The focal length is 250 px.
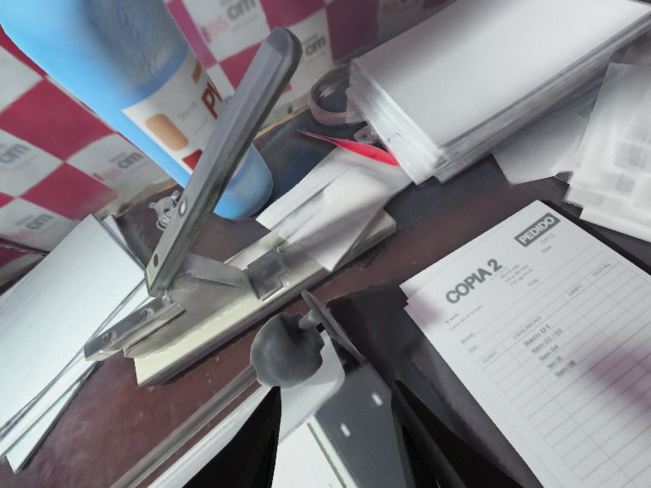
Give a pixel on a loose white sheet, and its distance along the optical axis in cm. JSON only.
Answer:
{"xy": [318, 206], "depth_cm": 24.1}

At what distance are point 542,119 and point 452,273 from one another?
0.575ft

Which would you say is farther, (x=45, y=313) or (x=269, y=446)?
(x=45, y=313)

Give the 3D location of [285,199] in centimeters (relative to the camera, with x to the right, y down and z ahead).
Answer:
(-4.1, -4.6, 25.8)

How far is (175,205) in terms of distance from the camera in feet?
0.991

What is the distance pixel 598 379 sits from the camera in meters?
0.156

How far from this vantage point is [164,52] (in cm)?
14.7

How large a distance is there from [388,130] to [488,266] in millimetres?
158

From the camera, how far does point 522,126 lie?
23.6cm

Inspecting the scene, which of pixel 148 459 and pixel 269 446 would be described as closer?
pixel 269 446

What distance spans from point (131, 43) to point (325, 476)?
10.66 inches

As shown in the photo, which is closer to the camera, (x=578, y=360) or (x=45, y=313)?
(x=578, y=360)

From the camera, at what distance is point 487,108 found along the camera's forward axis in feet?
0.710

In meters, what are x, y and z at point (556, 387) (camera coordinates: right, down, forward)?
(0.145, 0.090, 0.159)

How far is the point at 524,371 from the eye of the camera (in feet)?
0.544

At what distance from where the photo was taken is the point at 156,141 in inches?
6.92

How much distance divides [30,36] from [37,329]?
28.0 cm

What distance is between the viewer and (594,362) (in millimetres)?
159
